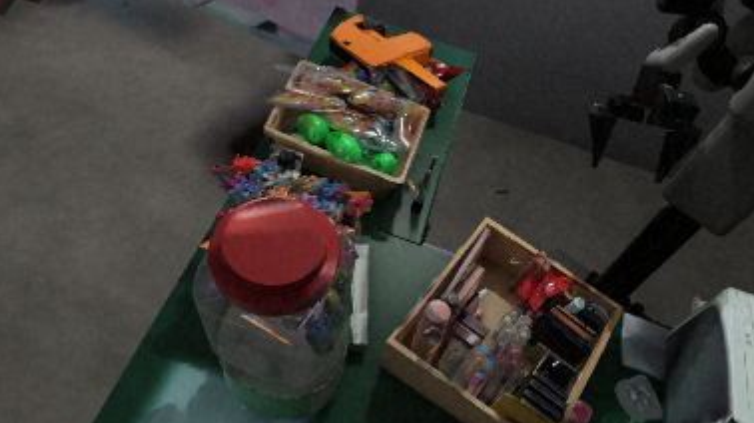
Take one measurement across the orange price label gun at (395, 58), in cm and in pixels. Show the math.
Physical size ≈ 23.2 cm
Edge pixels: (334, 30), (440, 80)
Size in the image = sqrt((440 - 334)^2 + (80 - 30)^2) = 117 px
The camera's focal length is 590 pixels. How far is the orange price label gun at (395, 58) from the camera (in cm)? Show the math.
Depth = focal length * physical size / size in the image = 590 * 23.2 / 117 = 117.0 cm
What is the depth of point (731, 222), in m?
1.262
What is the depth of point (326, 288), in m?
0.580
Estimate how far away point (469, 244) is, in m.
0.906
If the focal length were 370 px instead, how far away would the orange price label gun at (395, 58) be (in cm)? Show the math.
Depth = focal length * physical size / size in the image = 370 * 23.2 / 117 = 73.4 cm
